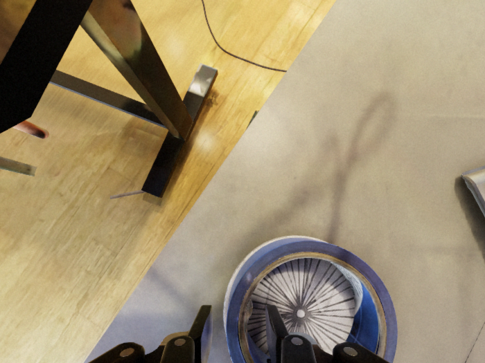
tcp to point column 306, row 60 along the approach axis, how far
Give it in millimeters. roughly 17 millimeters
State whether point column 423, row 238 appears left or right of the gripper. right
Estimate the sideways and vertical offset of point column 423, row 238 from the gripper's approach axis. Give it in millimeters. right by 138 millimeters, up by 49 millimeters
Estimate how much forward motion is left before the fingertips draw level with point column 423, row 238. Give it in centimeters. roughly 1.8 centimeters
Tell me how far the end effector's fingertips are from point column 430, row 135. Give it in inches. roughly 7.9 inches
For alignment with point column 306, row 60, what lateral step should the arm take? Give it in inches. right by 2.2 inches
